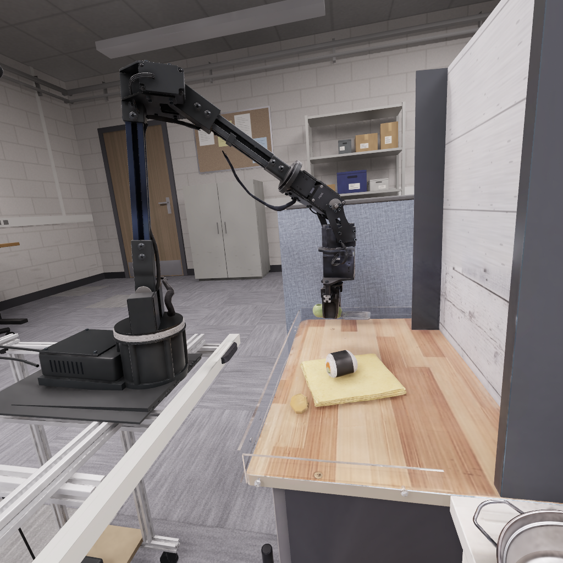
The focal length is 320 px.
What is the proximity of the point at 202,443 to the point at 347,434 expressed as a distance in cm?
103.4

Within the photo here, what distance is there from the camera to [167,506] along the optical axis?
36.83 inches

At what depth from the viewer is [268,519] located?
869 millimetres

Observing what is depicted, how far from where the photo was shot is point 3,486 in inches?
12.57

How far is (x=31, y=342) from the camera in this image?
0.703 metres

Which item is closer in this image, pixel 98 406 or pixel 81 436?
pixel 81 436

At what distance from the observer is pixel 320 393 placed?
0.378 meters

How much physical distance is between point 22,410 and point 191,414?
104.8 centimetres

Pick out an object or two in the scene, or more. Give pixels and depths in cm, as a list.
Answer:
- yellow cloth (367, 388): 38.0 cm

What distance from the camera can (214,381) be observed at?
1618 mm

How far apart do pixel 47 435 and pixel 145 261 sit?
4.420 ft

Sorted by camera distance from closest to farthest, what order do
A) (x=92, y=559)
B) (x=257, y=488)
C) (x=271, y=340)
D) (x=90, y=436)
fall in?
(x=90, y=436) < (x=92, y=559) < (x=257, y=488) < (x=271, y=340)

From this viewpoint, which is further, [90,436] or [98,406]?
[98,406]

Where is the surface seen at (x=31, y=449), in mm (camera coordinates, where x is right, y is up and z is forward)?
(-967, -649, 1224)

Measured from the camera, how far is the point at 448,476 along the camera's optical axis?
0.861 ft

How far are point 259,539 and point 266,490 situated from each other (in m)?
0.145

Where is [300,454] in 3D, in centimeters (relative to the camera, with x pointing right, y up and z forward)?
(1.8, -16.3, 29.9)

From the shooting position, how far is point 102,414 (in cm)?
37.7
